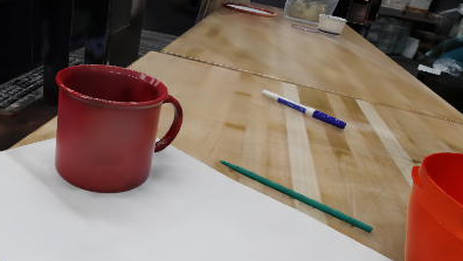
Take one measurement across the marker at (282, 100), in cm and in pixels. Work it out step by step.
True size ≈ 8.7 cm
Edges: (262, 92), (313, 113)
Apparent size = √((313 - 262)² + (113 - 92)²) = 55 px
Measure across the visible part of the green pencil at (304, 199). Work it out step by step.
True size ≈ 14.4 cm
Edges: (219, 161), (371, 230)
Apparent size = √((371 - 219)² + (230 - 161)²) = 167 px
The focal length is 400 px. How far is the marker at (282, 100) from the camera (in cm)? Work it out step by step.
Depth = focal length · true size / apparent size = 400 · 8.7 / 55 = 63.3 cm
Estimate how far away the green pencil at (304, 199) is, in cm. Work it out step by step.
Depth = focal length · true size / apparent size = 400 · 14.4 / 167 = 34.5 cm
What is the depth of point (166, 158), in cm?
38.8
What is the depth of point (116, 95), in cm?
36.6
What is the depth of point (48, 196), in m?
0.299
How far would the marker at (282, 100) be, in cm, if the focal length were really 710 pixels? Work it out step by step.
Depth = focal length · true size / apparent size = 710 · 8.7 / 55 = 112.3 cm
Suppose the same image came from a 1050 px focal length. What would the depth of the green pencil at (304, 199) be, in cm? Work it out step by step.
Depth = focal length · true size / apparent size = 1050 · 14.4 / 167 = 90.5 cm
